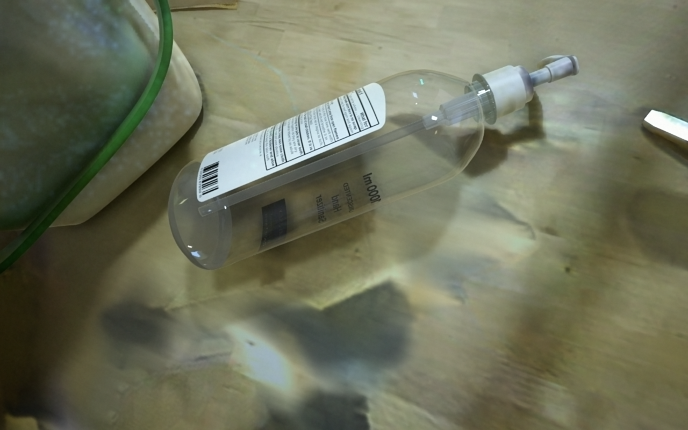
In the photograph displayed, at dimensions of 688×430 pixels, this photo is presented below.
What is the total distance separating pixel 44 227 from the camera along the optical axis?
272 millimetres

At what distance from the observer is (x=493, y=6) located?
1.050ft

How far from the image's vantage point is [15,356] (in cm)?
33.8

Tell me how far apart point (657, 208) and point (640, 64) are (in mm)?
106

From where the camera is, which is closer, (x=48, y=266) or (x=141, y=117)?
(x=141, y=117)

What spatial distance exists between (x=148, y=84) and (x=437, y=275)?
24.4 centimetres

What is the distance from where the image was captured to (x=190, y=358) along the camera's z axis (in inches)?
12.00

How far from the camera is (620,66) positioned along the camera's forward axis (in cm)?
28.8

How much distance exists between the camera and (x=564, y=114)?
288 millimetres

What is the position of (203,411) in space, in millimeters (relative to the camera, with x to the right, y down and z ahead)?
(-102, 144, 293)

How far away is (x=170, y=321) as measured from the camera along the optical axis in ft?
1.034

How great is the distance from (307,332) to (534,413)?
0.155 m

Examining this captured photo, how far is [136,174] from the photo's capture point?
33.9 centimetres

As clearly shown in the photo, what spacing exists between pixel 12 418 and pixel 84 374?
7.1 cm

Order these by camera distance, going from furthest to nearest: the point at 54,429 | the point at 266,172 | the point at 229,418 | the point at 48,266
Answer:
the point at 48,266 > the point at 54,429 > the point at 229,418 > the point at 266,172

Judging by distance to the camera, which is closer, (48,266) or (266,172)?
(266,172)

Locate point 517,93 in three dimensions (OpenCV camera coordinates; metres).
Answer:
(0.106, -0.074, 0.245)

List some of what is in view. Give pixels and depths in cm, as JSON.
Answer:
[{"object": "pump bottle", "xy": [357, 144], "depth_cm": 22.6}]
